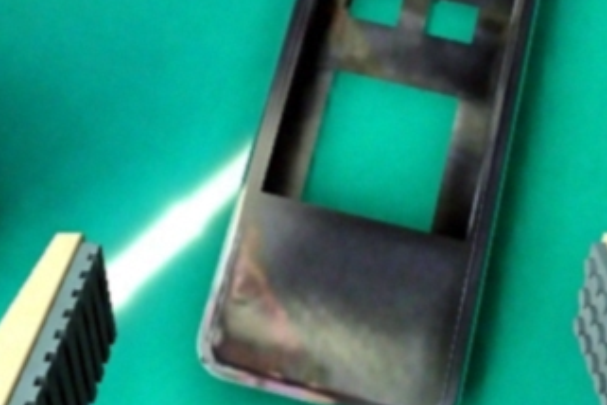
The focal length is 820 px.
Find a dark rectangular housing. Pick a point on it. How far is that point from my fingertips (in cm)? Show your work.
Where the fingertips would meet: pixel (343, 239), depth ≈ 14.4 cm
Dark rectangular housing: pixel (379, 328), depth ≈ 17.0 cm
Ahead = object depth - fingertip depth = 17.0 - 14.4 = 2.6 cm
Right of the fingertips ≈ 0.8 cm
Down from the fingertips ≈ 2.2 cm
Straight-line distance = √(ahead² + right² + down²) = √(2.6² + 0.8² + 2.2²) = 3.5 cm
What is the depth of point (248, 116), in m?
0.196
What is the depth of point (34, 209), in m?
0.190
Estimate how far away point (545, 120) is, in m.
0.196
